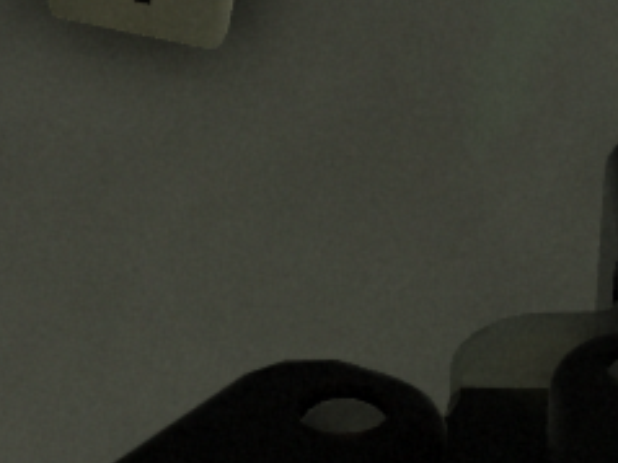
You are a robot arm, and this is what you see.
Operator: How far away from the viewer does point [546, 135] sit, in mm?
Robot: It's about 229mm away.
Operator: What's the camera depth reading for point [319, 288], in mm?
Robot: Point [319, 288] sits about 239mm away.
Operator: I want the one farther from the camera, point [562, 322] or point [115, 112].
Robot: Point [115, 112] lies farther out.
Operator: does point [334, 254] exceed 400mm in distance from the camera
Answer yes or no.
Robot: no
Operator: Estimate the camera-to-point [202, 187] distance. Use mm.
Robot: That's 235mm.
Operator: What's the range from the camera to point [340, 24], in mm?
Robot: It's about 226mm away.
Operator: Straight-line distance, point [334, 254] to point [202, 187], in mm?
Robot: approx 17mm
